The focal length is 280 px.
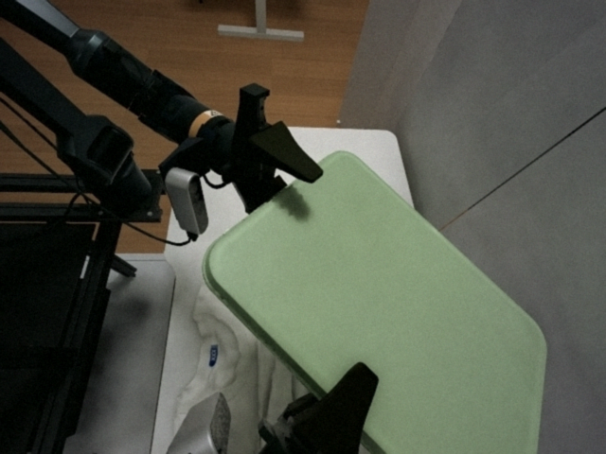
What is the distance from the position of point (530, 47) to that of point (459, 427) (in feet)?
1.745

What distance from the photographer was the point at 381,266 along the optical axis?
30.4 centimetres

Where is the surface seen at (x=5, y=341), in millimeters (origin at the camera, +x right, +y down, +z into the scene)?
(-520, 201, 484)

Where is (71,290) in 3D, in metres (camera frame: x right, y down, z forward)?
(-0.442, 0.122, 0.530)

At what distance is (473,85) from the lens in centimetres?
54.4

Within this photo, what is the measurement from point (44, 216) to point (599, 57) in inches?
36.68

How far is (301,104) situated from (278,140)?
1774mm

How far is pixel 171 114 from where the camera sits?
32.4 cm

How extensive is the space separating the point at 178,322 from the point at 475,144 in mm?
676

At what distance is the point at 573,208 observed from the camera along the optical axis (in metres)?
0.359

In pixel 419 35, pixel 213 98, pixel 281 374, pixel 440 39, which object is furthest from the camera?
pixel 213 98

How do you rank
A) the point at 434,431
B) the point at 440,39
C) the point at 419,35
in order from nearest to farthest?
the point at 434,431
the point at 440,39
the point at 419,35

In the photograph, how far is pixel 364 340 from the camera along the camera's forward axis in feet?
0.842

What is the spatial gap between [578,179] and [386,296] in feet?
0.996

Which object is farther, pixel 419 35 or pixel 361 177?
pixel 419 35

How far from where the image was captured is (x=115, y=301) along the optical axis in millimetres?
920

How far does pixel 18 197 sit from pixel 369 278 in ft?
6.196

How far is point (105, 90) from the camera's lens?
1.022ft

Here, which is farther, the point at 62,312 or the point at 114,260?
the point at 114,260

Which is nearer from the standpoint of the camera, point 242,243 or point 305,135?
point 242,243

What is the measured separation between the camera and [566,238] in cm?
36.6

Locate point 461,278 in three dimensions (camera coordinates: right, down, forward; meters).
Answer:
(0.196, 0.064, 0.343)

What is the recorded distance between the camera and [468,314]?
319 millimetres
